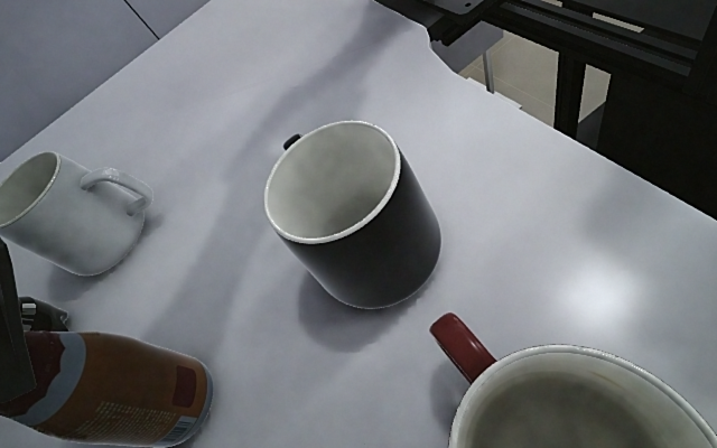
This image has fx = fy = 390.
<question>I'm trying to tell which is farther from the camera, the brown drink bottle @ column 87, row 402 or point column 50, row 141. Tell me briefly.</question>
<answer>Point column 50, row 141 is deeper.</answer>
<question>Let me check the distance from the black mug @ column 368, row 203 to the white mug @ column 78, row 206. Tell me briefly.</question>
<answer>My estimate is 254 mm.</answer>
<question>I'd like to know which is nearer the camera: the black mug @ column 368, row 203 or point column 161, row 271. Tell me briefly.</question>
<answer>Going with the black mug @ column 368, row 203.</answer>
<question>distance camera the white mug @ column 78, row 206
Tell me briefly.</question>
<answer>Estimated at 341 mm.</answer>
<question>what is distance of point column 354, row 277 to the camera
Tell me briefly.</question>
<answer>Its depth is about 220 mm.</answer>
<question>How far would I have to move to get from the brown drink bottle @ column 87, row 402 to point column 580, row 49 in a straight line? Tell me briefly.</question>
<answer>522 mm or so.</answer>
